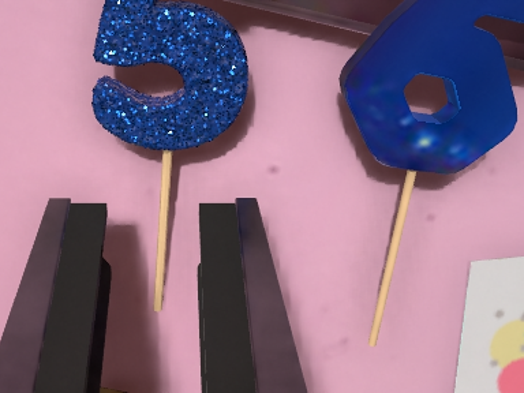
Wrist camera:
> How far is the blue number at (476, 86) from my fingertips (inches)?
3.0
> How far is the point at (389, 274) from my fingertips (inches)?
2.4
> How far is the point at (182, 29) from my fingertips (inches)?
1.8
